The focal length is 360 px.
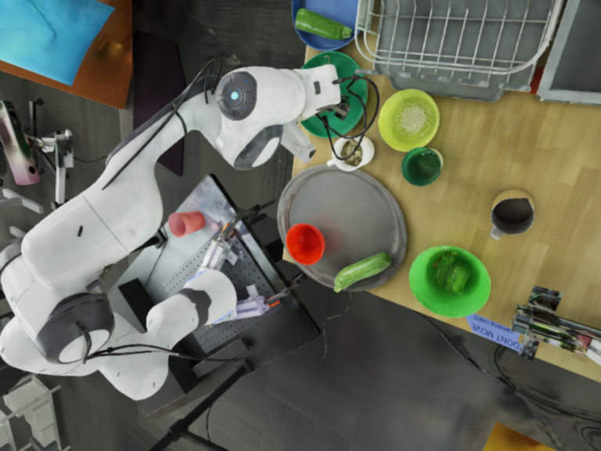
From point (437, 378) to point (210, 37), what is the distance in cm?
204.8

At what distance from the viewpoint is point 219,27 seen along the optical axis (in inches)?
71.77

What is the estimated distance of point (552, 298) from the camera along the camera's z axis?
2.352 ft

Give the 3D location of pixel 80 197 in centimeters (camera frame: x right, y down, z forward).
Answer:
(-30.6, -3.9, 50.1)

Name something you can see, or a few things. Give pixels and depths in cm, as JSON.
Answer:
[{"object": "large zucchini", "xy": [379, 261], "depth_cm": 83.9}, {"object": "white mug", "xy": [367, 148], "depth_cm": 77.1}, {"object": "grey dish rack", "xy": [362, 16], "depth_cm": 66.6}, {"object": "yellow bowl", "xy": [391, 139], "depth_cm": 76.7}, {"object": "dark green cup", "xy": [425, 168], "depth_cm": 77.2}, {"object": "metal pitcher", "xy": [520, 216], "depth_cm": 70.5}]

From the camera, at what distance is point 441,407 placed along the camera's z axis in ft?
5.76

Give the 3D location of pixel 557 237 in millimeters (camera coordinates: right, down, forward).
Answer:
(490, 23, 686)

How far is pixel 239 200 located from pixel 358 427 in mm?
1464

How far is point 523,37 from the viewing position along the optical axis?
0.61 m

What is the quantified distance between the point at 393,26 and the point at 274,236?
1.41 metres

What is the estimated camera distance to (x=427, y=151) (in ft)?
2.49

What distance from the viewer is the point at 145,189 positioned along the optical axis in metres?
0.53

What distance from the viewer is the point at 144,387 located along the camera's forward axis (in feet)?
2.52

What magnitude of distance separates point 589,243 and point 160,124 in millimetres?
790

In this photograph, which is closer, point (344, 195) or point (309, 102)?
point (309, 102)

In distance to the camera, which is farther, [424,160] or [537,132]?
[424,160]

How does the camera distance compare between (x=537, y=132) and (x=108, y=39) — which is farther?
(x=108, y=39)

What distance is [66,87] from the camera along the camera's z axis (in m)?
1.96
